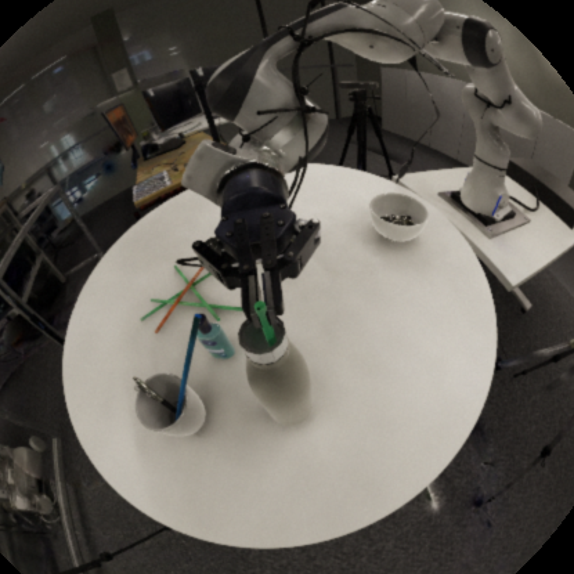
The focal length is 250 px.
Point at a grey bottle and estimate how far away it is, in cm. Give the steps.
Pixel: (291, 381)
Edge pixels: (247, 378), (307, 363)
Apparent span = √((307 − 247)² + (378 − 363)²) = 62 px
Physical span ≈ 6.1 cm
Distance = focal length × physical span ÷ apparent span = 250 × 6.1 ÷ 62 = 24.6 cm
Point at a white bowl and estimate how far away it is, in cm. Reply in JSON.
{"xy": [390, 205], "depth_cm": 59.7}
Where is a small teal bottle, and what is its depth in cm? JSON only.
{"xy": [217, 346], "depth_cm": 42.1}
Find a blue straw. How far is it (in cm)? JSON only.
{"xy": [179, 405], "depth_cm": 33.4}
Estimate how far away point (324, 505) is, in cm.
27.9
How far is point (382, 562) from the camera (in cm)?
55.0
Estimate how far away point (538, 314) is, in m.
0.995
